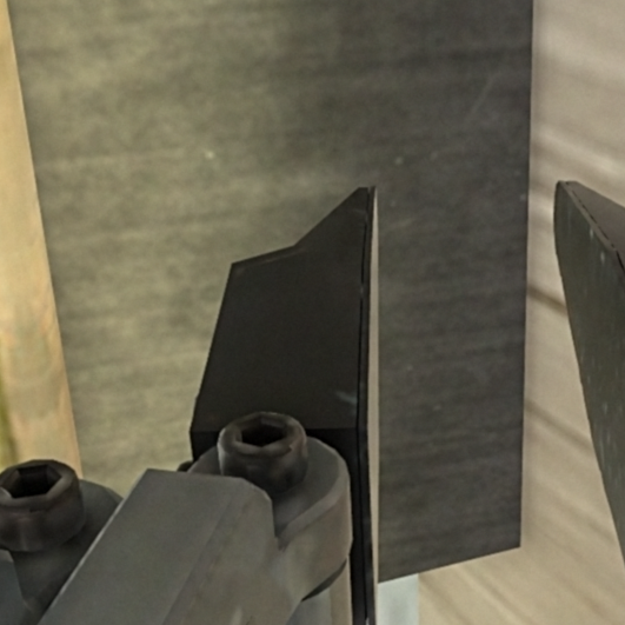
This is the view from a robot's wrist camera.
### Need to know the nearer one: the spot at pixel <5, 314> or the spot at pixel <10, 537>.
Should be the spot at pixel <10, 537>.

### Need to know the nearer one: the spot at pixel <504, 496> or the spot at pixel <164, 18>.
Should be the spot at pixel <164, 18>.

### Give the depth of the spot at pixel <126, 46> relative to the camera. Use inches.
It's about 6.8 in away.

### For this image, determine the depth of the spot at pixel <30, 444>. Use inches.
Approximately 7.5 in.

### Report the depth value at the spot at pixel <436, 248>. Use inches.
Looks like 7.7 in.

### How far would I have to move to get from the spot at pixel <504, 496> to the spot at pixel <10, 537> in a straight line, in inches?
About 6.5 in, straight-line.

